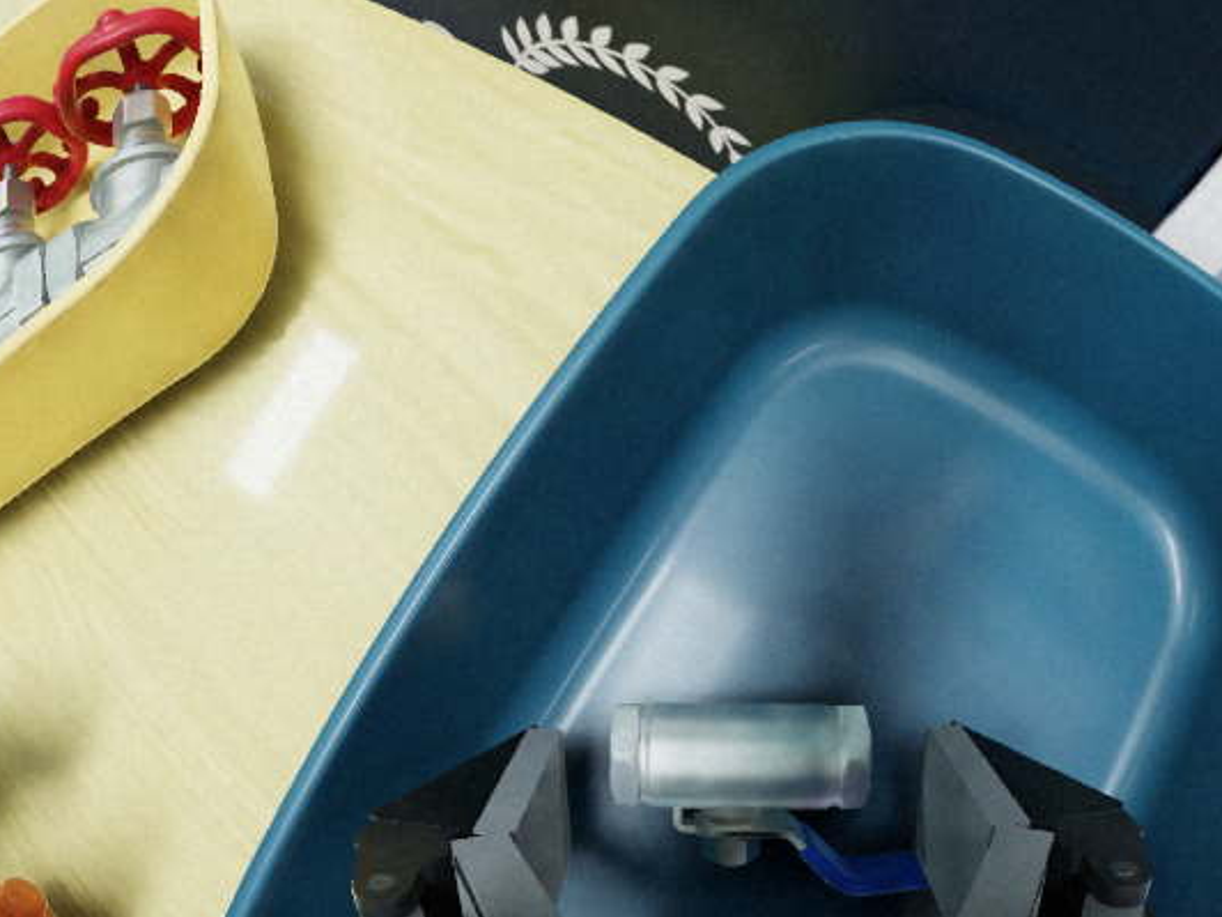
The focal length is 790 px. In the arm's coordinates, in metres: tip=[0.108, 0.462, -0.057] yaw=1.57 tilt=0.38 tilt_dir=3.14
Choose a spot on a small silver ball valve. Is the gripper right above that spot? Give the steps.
Small silver ball valve: at (722, 745)
Where the gripper would land: (743, 778)
Offset right in the image ~ -0.004 m
Offset up in the image ~ 0.007 m
Image right, in the arm's axes = (cos(yaw), sin(yaw)) = (cos(1.57), sin(1.57)) = (0.001, 1.000)
Image up, in the arm's axes = (-sin(yaw), cos(yaw)) = (-1.000, 0.001)
Move = offset right * image right + offset up * image up = -0.004 * (0.001, 1.000) + 0.007 * (-1.000, 0.001) = (-0.007, -0.004) m
Goal = tip + move = (0.108, 0.462) + (-0.007, -0.004) = (0.101, 0.458) m
Distance to move = sqrt((-0.007)**2 + (-0.004)**2) = 0.008 m
Lined up (within 0.02 m)? 0.008 < 0.02, so yes
